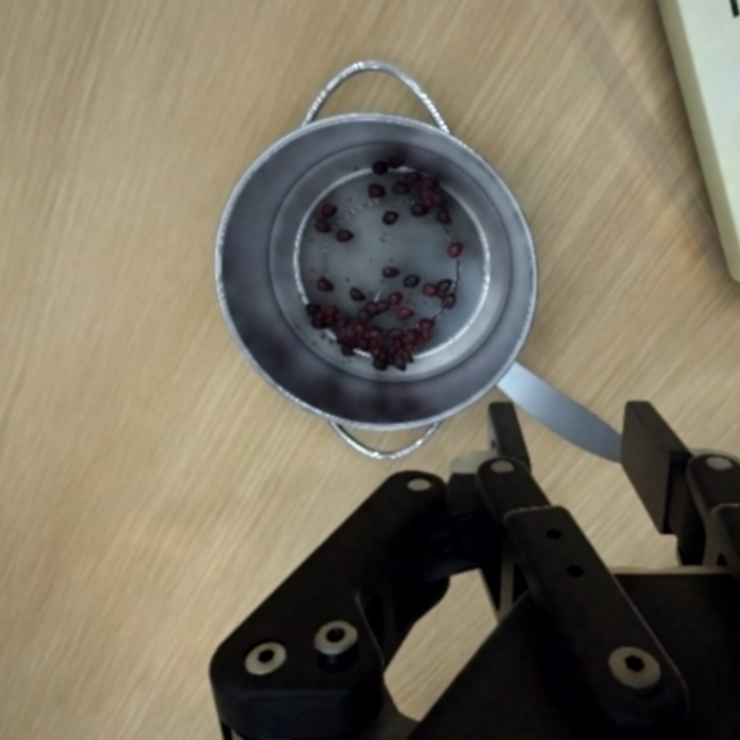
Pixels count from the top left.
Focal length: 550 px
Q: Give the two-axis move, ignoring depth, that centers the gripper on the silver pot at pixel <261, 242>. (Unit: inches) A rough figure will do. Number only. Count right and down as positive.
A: -5, -2
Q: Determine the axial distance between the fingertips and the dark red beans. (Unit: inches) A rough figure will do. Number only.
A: 4
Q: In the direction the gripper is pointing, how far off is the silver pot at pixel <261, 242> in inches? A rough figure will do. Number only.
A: 4
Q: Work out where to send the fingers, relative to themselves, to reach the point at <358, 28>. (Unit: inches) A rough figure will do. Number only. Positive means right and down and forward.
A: -3, -5, +4
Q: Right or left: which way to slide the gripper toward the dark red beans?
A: left
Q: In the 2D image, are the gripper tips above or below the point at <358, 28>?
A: below
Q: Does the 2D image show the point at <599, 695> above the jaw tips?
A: no
